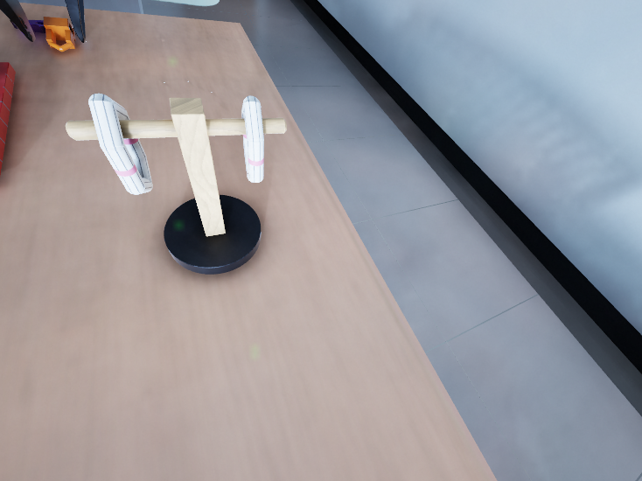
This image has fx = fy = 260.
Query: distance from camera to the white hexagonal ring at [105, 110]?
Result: 3.7 inches
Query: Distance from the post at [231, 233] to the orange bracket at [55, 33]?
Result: 12.3 inches
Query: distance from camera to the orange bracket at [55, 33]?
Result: 10.7 inches
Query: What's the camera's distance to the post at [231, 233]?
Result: 6.9 inches
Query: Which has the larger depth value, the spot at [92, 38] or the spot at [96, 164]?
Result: The spot at [92, 38]
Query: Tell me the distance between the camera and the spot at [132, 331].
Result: 5.7 inches
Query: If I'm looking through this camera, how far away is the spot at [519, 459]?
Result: 31.8 inches
